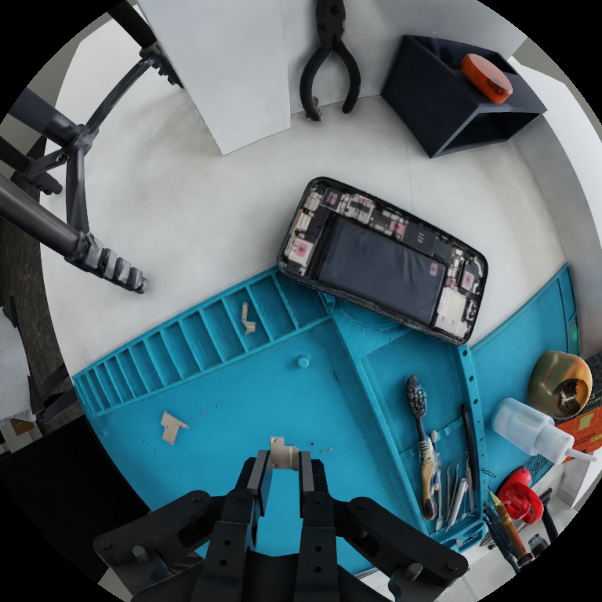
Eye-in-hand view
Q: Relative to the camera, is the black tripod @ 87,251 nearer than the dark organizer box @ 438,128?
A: Yes.
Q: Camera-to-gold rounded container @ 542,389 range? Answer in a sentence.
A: The gold rounded container @ 542,389 appears at a camera distance of 0.139 m.
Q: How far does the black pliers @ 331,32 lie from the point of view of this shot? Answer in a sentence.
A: From the lens, the black pliers @ 331,32 are about 0.077 m away.
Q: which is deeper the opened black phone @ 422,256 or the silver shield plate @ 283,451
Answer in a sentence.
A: Between the opened black phone @ 422,256 and the silver shield plate @ 283,451, the greater distance from the camera belongs to the opened black phone.
